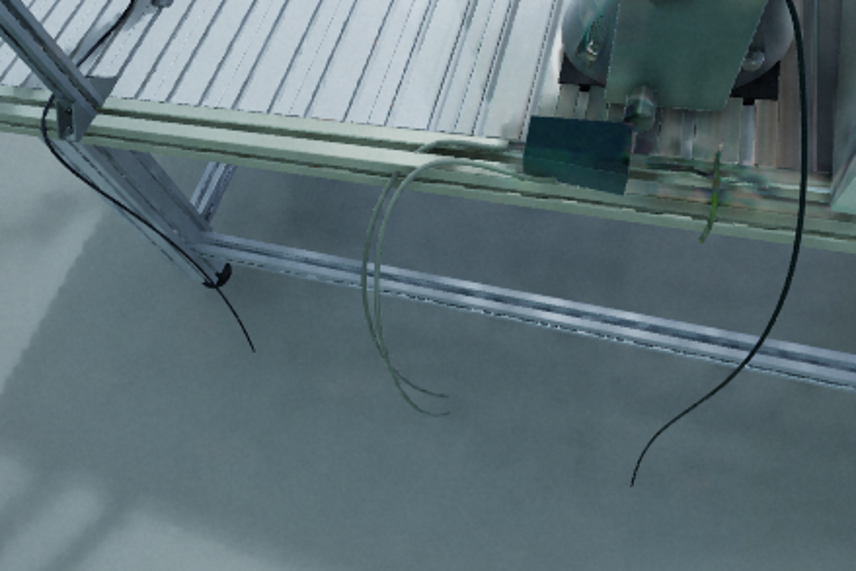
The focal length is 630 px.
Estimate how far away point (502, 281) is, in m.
1.323
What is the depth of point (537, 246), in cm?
134.4
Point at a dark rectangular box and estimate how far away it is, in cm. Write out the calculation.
Pixel: (583, 156)
Edge pixels: (524, 148), (629, 159)
Span in the image = √((629 − 524)² + (159 − 148)²) = 106 px
Actual span ≈ 8.4 cm
Distance from the camera = focal length × actual span / span in the image = 630 × 8.4 / 106 = 49.9 cm
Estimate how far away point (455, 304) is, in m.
1.161
